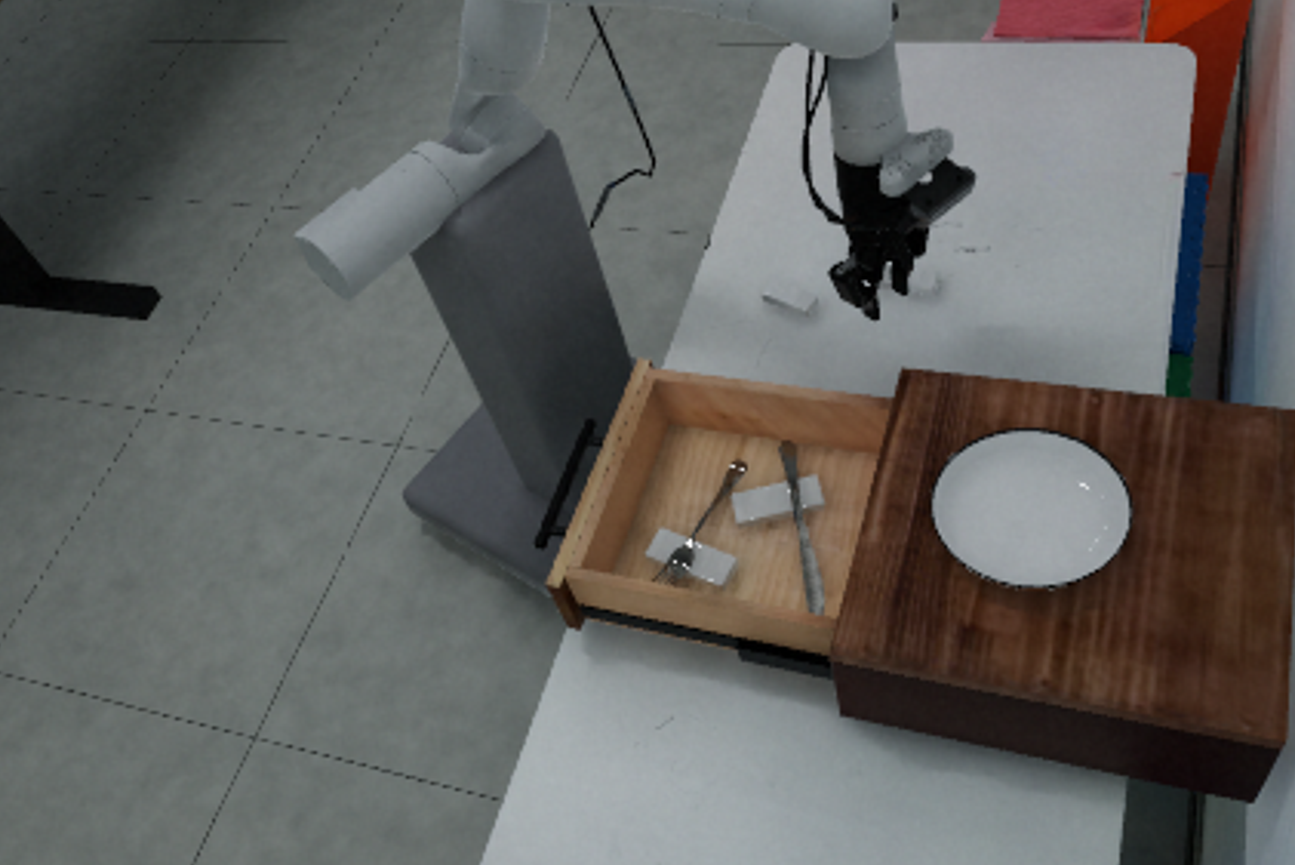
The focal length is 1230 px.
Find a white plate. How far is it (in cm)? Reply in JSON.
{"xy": [1010, 537], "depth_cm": 115.8}
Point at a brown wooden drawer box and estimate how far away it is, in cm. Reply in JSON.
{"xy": [1204, 577], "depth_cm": 109.6}
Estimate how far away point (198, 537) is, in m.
2.275
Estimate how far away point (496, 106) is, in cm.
148.4
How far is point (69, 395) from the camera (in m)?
2.588
